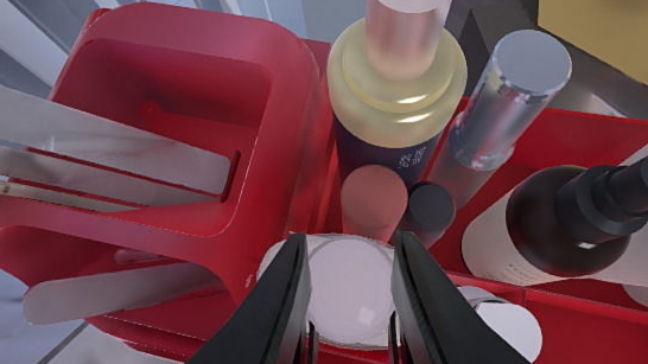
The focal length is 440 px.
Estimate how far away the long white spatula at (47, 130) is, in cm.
18.0
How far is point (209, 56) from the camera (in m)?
0.19
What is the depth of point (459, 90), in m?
0.14
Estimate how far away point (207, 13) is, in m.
0.19
